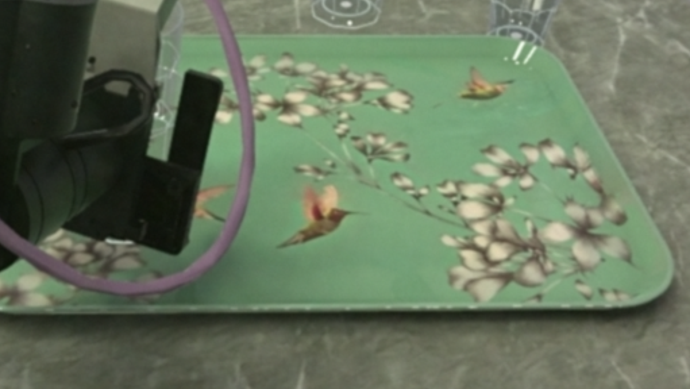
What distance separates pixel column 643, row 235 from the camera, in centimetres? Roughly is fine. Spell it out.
Sixty-four centimetres
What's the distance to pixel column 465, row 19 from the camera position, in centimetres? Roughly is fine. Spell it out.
Eighty-seven centimetres
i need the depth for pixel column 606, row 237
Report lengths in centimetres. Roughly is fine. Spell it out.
Sixty-five centimetres
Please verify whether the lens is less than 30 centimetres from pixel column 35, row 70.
Nope
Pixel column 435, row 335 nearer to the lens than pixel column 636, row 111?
Yep
